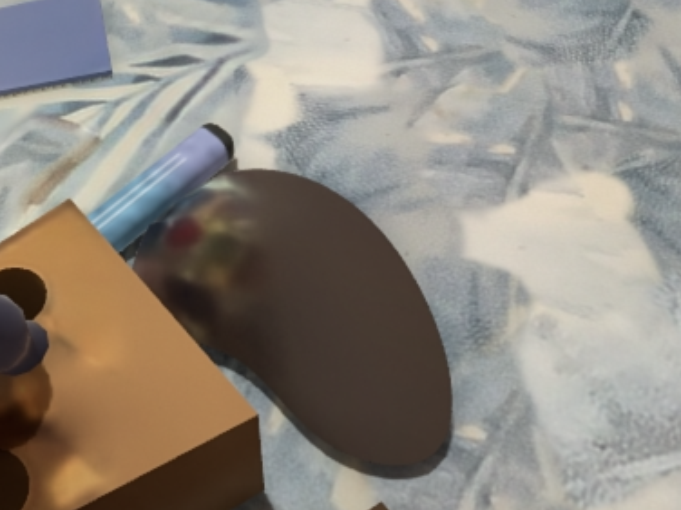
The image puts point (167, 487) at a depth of 27.8 centimetres.
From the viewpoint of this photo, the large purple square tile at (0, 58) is 43.5 centimetres away.
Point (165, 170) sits 38.5 centimetres from the camera.
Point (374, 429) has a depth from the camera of 33.3 centimetres.
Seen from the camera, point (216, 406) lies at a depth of 27.2 centimetres.
